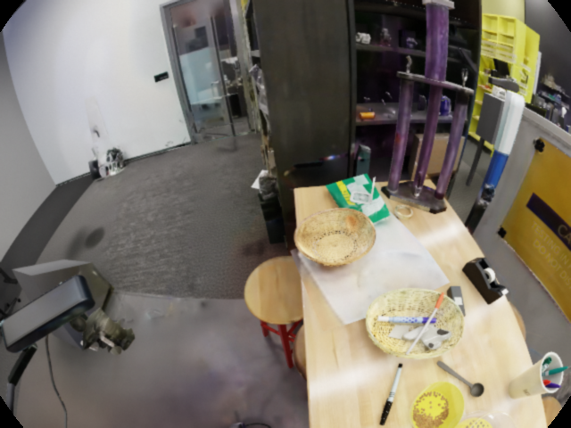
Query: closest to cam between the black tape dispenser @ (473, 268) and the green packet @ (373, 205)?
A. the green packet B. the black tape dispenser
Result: B
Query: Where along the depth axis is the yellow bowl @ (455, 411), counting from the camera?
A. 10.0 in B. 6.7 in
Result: A
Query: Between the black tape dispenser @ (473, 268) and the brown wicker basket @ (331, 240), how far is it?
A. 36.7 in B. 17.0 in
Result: B
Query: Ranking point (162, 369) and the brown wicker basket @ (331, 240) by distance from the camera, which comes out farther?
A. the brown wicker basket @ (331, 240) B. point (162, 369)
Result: B
